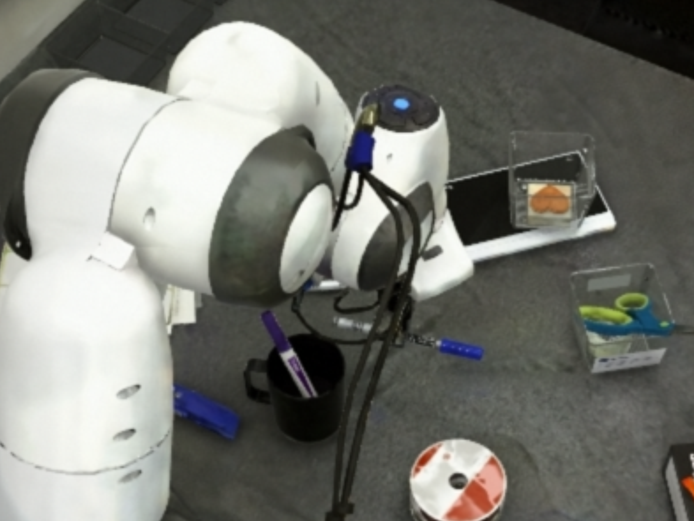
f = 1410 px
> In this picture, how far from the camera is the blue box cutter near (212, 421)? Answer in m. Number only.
1.54
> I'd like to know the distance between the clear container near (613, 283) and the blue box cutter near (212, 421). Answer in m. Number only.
0.48
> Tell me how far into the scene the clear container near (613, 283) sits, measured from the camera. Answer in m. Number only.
1.59
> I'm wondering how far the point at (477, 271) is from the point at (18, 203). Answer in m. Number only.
0.90
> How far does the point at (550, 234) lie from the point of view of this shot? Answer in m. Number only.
1.68
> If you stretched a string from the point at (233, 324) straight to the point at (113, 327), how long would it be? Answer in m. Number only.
0.84
